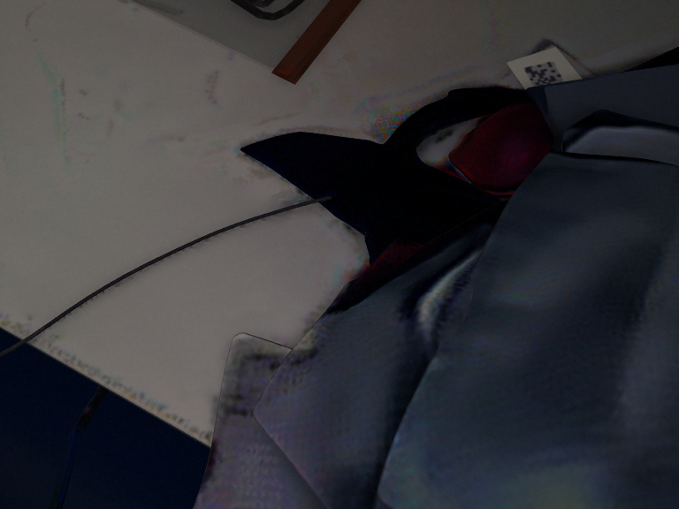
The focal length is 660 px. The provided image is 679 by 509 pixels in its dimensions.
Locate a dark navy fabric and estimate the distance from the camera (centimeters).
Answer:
(367,189), 39.4 centimeters

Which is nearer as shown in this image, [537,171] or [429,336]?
[429,336]

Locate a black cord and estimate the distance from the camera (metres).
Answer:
(8, 350), 0.356 metres

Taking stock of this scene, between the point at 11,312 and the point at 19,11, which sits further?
the point at 19,11

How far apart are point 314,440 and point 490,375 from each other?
92 millimetres

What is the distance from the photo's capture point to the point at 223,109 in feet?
1.398

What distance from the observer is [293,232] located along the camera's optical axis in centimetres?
38.6

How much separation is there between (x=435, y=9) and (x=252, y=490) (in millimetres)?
332

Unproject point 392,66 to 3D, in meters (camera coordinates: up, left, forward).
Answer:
(0.124, -0.035, 0.434)

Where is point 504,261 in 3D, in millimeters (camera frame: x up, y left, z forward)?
(-3, -83, 332)

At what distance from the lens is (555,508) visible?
0.277 metres

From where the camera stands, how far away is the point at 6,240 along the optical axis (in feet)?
1.289

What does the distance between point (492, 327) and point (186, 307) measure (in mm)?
168

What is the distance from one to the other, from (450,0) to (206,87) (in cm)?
17.9

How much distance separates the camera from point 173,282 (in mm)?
376

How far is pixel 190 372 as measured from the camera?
1.161 ft

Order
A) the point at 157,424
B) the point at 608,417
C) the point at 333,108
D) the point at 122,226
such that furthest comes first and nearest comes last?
1. the point at 157,424
2. the point at 333,108
3. the point at 122,226
4. the point at 608,417

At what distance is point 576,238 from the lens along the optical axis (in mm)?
326

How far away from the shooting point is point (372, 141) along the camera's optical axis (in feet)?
1.339
